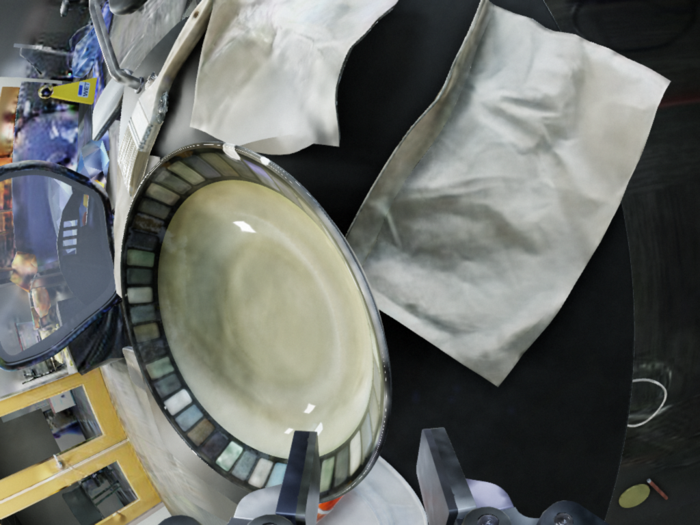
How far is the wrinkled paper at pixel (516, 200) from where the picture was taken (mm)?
125 mm.

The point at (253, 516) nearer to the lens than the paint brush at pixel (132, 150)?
Yes.

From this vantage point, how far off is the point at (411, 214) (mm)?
148 mm.

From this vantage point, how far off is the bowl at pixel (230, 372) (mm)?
214 mm.

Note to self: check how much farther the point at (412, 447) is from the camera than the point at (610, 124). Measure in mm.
78 mm.

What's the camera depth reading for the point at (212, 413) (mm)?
201 mm.

